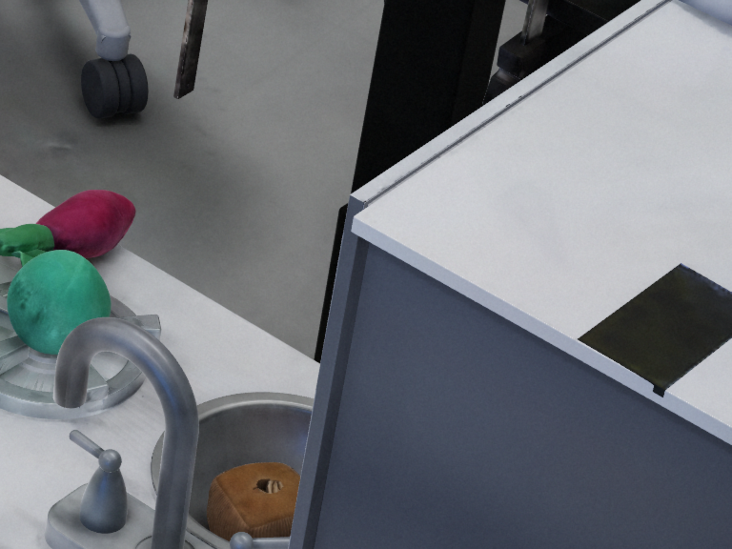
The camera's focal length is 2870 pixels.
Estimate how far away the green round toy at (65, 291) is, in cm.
181.9
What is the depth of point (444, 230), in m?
1.377
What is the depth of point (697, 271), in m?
1.375
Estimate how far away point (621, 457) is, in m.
1.365
